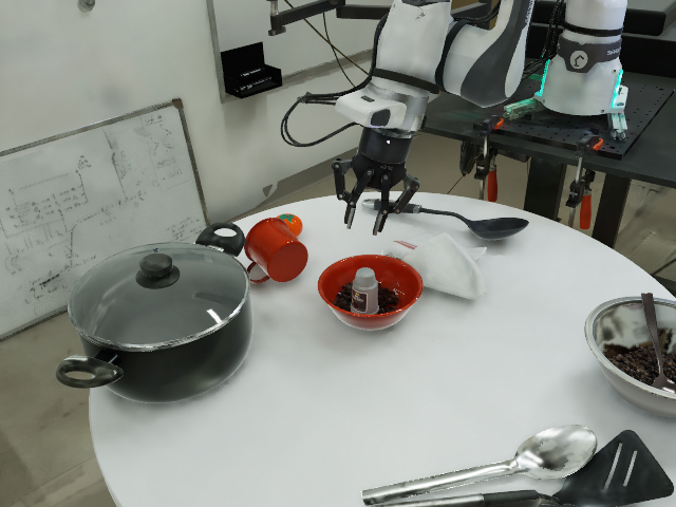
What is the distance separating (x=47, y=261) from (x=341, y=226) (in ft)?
4.400

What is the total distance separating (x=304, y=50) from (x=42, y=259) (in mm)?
1341

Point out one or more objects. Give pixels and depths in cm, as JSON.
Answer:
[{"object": "black pot", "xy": [184, 364], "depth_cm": 78.0}, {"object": "black spatula", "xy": [583, 489], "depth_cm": 67.6}, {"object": "white towel", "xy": [436, 255], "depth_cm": 100.8}, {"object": "red mug", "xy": [279, 264], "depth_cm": 101.6}, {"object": "glass pot lid", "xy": [153, 293], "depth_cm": 80.9}, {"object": "metal utensil", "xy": [543, 463], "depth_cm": 72.3}]

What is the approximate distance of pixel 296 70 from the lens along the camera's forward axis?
8.539 ft

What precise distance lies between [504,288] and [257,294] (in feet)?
1.356

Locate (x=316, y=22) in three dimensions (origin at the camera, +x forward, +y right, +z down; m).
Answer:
(2.582, -0.092, -0.978)

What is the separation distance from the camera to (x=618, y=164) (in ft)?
3.751

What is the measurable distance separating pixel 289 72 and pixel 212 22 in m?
0.444

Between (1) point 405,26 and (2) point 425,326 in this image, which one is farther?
(2) point 425,326

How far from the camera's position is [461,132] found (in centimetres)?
129.6

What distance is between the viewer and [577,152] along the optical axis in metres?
1.124

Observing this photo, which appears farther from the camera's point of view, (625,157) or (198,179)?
(198,179)

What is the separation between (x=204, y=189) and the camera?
2.504m

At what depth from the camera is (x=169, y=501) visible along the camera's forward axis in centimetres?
69.8

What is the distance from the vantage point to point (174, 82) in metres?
2.227

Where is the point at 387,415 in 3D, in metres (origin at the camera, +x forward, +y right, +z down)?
(0.795, 0.064, 0.211)

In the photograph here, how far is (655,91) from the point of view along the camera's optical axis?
1.440 meters

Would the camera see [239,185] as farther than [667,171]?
Yes
